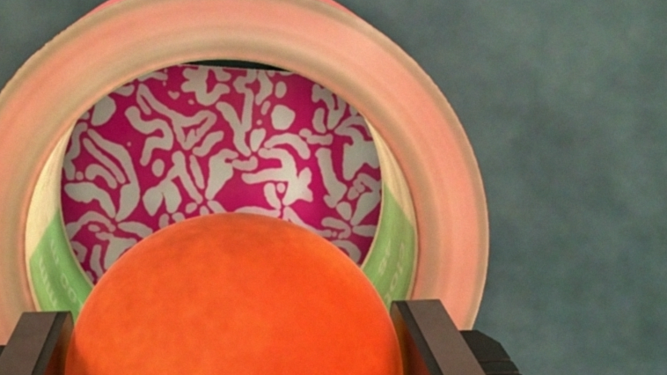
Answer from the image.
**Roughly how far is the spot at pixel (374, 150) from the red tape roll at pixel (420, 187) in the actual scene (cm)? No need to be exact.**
4 cm.

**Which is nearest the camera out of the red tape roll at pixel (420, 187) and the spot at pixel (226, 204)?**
The red tape roll at pixel (420, 187).

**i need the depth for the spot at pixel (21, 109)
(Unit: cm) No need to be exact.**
19 cm.

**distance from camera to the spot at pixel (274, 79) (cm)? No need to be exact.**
23 cm.

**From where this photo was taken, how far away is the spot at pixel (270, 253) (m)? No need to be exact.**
0.14 m.

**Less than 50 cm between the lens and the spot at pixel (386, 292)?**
Yes.

